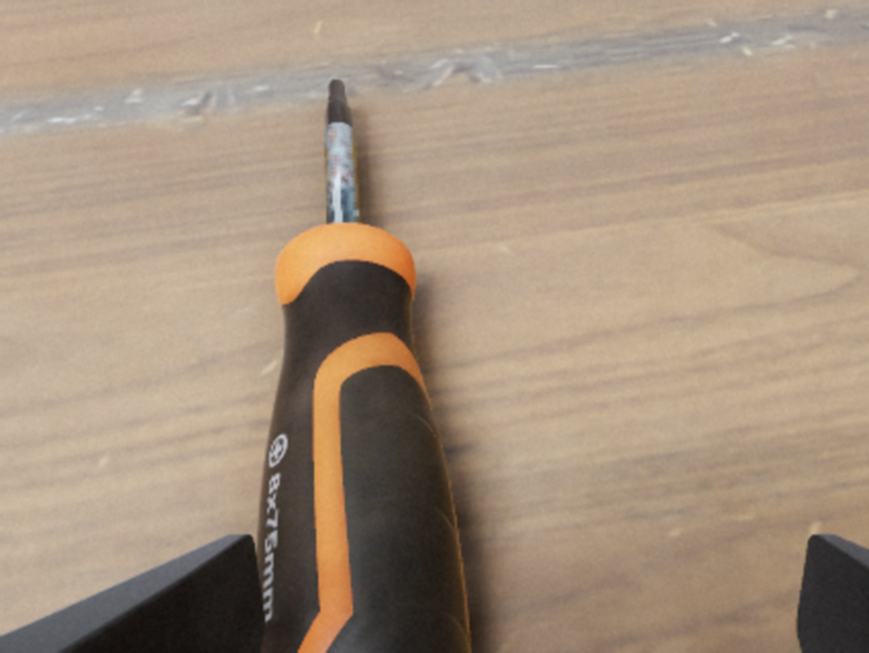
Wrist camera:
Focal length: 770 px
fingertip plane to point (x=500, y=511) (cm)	6.8
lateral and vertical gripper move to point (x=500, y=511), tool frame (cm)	left by 0.6, down by 3.6
